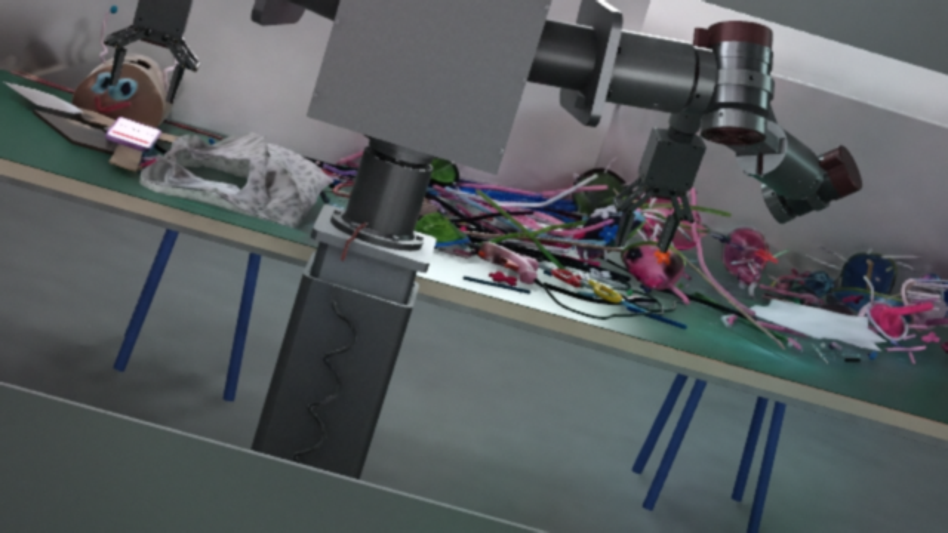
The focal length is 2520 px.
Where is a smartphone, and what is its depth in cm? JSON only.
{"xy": [144, 135], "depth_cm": 414.1}
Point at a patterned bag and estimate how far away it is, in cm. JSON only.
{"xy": [273, 196], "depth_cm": 399.4}
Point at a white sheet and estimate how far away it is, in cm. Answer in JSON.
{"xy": [810, 317], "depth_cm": 435.4}
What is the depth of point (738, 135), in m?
3.52
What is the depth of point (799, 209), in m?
3.77
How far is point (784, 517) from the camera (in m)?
5.81
